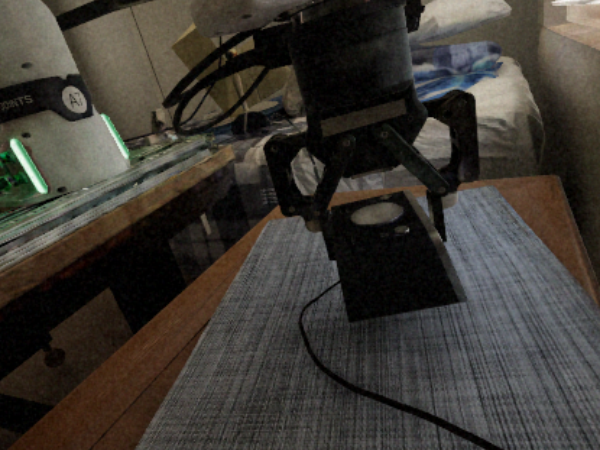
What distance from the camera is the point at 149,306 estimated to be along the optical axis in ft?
1.89

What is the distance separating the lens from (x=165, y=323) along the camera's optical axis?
1.339 ft

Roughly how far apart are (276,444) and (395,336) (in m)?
0.12

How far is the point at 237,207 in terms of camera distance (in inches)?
40.59

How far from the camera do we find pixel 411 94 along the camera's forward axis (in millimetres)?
245

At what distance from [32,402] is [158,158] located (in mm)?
992

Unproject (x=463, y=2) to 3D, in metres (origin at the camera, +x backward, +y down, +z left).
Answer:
(-1.112, -0.635, -0.466)

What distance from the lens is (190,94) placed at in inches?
10.79

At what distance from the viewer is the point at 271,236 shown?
1.791 ft

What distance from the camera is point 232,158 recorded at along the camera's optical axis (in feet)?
2.58

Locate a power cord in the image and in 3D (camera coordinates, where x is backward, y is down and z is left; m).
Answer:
[444,424], at (-0.202, 0.107, -0.077)

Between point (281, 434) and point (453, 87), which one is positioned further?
point (453, 87)

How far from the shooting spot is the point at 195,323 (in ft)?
1.29

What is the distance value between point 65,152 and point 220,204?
0.56m

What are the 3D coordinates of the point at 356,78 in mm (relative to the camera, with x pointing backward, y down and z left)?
(-222, -84, -32)

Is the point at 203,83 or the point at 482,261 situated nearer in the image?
the point at 203,83

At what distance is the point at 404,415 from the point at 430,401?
2.0cm

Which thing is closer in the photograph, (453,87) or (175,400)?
(175,400)

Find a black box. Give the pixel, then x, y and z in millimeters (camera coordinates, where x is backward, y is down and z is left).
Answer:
[406,274], at (-256, 33, -72)
